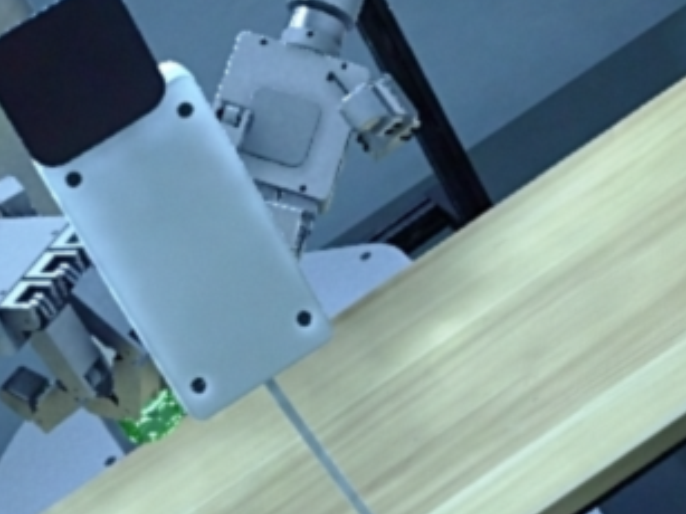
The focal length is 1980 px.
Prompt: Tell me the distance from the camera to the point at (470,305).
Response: around 1364 millimetres

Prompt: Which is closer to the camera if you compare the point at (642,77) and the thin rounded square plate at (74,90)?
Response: the thin rounded square plate at (74,90)

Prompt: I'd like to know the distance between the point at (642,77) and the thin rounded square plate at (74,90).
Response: around 1952 millimetres

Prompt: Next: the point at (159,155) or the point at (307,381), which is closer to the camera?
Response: the point at (159,155)

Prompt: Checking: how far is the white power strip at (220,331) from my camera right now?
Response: around 1039 millimetres

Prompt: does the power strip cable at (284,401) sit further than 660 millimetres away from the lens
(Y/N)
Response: Y

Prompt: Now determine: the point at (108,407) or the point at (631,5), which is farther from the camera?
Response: the point at (631,5)

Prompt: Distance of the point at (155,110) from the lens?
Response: around 980 millimetres

